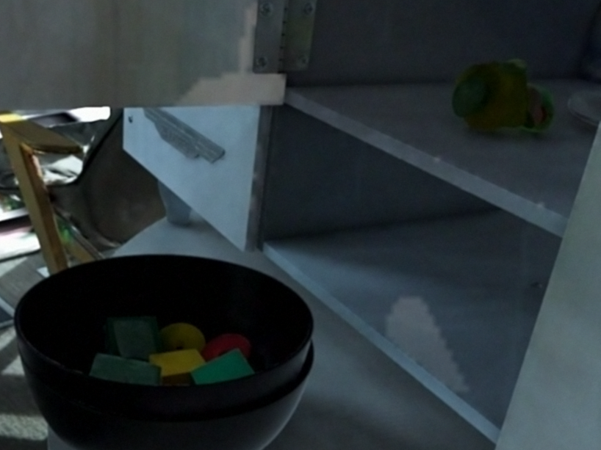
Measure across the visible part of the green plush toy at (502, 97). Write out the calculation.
True size ≈ 3.5 cm
Edges: (502, 126), (503, 63)
Apparent size = √((503 − 502)² + (126 − 63)²) = 63 px
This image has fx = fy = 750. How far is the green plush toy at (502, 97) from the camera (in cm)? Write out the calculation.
Depth = focal length × true size ÷ apparent size = 750 × 3.5 ÷ 63 = 41.7 cm
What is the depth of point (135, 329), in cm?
47.5
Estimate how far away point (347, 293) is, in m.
0.48
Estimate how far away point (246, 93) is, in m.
0.47
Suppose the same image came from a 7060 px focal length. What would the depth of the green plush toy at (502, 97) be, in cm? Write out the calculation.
Depth = focal length × true size ÷ apparent size = 7060 × 3.5 ÷ 63 = 392.2 cm
